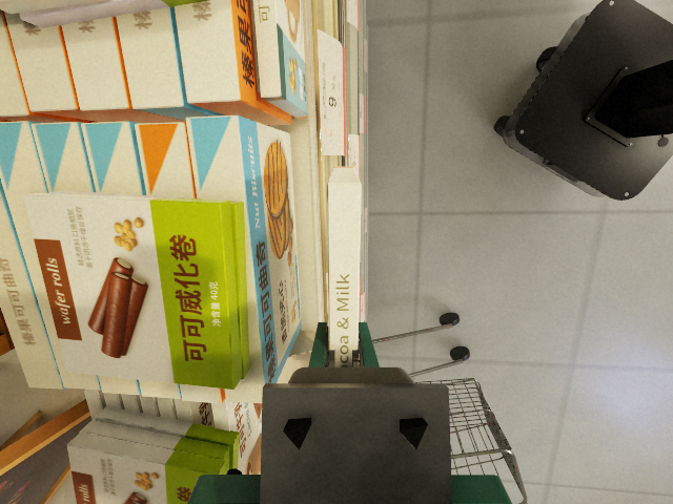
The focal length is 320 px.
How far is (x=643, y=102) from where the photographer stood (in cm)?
81.3

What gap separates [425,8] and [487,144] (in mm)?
608

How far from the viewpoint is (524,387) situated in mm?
1692

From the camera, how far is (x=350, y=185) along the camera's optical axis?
4.09 inches

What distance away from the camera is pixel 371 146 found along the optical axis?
4.759ft

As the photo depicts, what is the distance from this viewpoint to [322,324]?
0.14m

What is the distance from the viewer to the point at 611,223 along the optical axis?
1.42 meters

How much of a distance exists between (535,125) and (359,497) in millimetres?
1257

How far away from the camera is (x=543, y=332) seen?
1596mm

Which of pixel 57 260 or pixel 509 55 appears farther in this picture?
pixel 509 55

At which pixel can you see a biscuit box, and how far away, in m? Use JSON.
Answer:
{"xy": [155, 35], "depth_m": 0.144}

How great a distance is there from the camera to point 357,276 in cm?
11.4

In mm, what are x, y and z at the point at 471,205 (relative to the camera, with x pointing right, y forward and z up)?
(629, 1470, 218)

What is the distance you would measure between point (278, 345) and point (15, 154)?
182 millimetres

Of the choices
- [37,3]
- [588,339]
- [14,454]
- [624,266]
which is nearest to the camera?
[37,3]

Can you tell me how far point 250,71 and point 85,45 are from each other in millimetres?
76

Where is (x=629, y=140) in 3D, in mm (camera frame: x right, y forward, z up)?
(925, 997, 354)

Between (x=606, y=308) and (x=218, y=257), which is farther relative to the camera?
(x=606, y=308)
